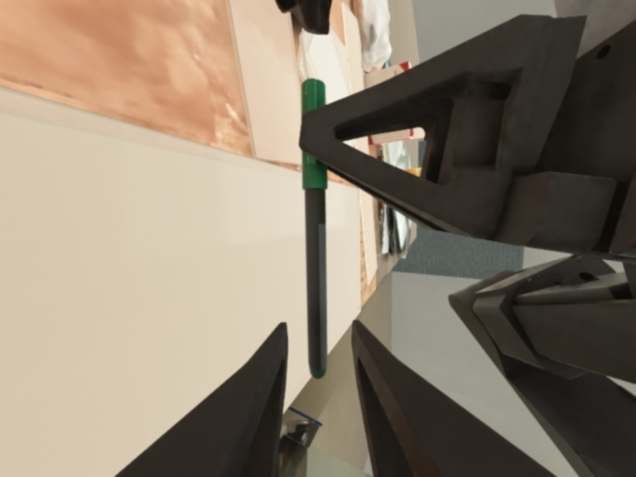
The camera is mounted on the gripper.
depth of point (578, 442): 224 mm
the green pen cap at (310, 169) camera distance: 100 mm
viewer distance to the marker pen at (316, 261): 105 mm
